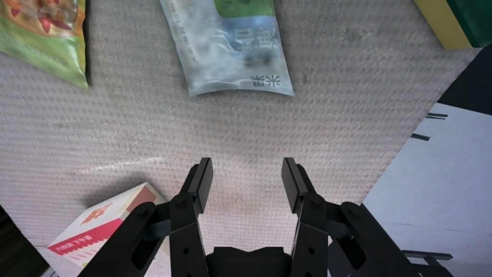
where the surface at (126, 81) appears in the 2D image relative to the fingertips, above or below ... above
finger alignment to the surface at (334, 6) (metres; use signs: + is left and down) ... (-0.081, -0.120)
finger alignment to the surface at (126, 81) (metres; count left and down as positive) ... (0.134, -0.054)
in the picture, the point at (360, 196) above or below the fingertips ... below
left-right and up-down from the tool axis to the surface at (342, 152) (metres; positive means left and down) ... (-0.136, 0.041)
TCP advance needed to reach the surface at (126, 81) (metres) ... 0.080
